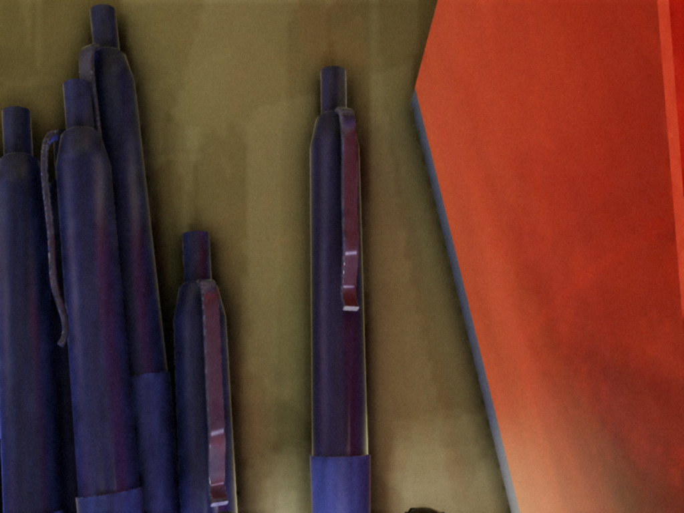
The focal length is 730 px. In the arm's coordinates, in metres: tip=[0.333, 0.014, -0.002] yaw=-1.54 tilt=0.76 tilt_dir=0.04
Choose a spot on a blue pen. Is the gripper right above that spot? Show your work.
Blue pen: at (334, 253)
Where the gripper would land: (326, 498)
Gap right in the image ≈ 0.003 m
Gap up in the image ≈ 0.050 m
Image right, in the arm's axes = (cos(yaw), sin(yaw)) = (cos(-1.54), sin(-1.54)) = (0.031, -1.000)
Image up, in the arm's axes = (-sin(yaw), cos(yaw)) = (1.000, 0.031)
Move = gap right × image right + gap up × image up = 0.003 × (0.031, -1.000) + 0.050 × (1.000, 0.031) = (0.050, -0.001) m
Target = tip + move = (0.333, 0.014) + (0.050, -0.001) = (0.383, 0.013) m
Distance to move = √(0.050² + (-0.001)²) = 0.050 m
Lined up (within 0.02 m)? 0.050 ≥ 0.02, so no
